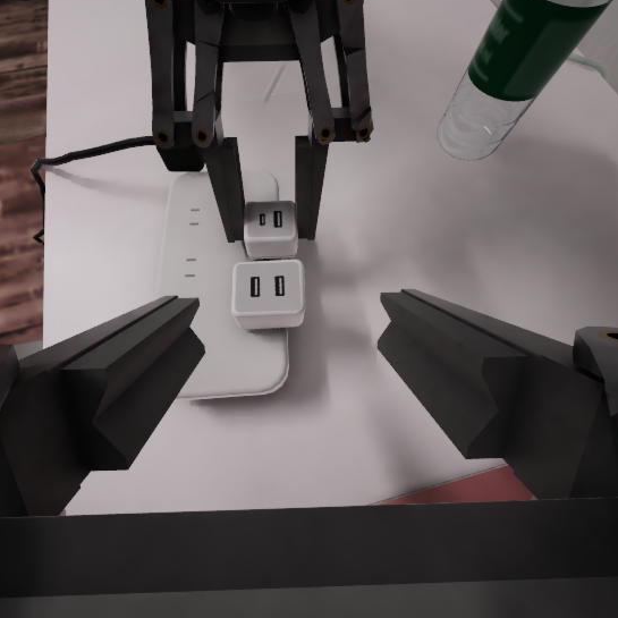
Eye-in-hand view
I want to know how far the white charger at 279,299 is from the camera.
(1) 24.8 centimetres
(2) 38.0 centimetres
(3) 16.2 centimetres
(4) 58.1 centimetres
(3)
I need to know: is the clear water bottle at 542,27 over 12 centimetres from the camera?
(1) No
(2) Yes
(2)
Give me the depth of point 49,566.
1.7 centimetres.
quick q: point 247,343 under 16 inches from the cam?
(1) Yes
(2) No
(1)
